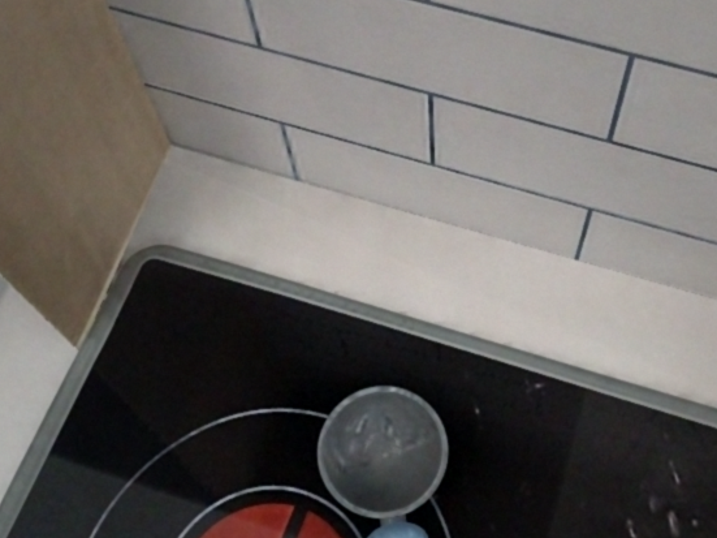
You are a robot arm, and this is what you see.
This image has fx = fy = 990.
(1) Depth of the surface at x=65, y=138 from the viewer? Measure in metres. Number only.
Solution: 0.282
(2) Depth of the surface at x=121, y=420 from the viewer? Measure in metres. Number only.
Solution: 0.308
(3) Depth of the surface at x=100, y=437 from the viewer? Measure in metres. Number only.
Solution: 0.306
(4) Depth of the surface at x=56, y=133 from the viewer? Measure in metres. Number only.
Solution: 0.277
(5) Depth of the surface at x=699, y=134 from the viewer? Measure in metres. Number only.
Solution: 0.239
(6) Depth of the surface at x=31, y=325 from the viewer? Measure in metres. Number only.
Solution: 0.328
